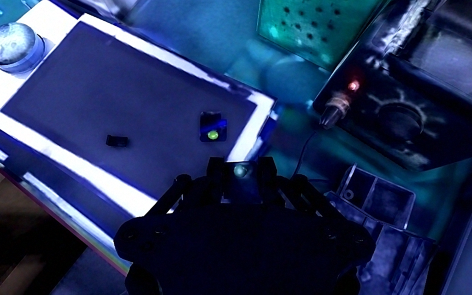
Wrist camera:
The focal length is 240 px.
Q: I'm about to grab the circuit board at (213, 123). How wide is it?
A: I'd estimate 1.0 in.
